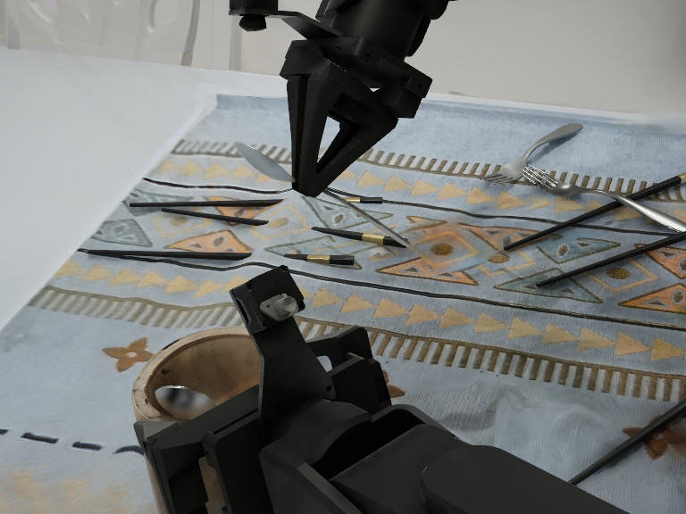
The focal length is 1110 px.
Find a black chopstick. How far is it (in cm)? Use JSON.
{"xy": [559, 227], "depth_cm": 98.2}
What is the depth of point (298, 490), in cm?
52.6
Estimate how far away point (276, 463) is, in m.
0.537
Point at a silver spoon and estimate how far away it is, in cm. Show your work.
Position in the image: (263, 167)
Opposite edges: (234, 144), (290, 181)
Apparent span = sqrt((290 - 234)^2 + (181 - 144)^2) = 67 px
Physical span: about 4.6 cm
Distance from the camera = focal length * physical span / apparent span = 1110 * 4.6 / 67 = 76.2 cm
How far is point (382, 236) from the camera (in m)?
0.979
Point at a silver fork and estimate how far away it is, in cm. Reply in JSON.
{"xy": [673, 226], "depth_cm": 97.2}
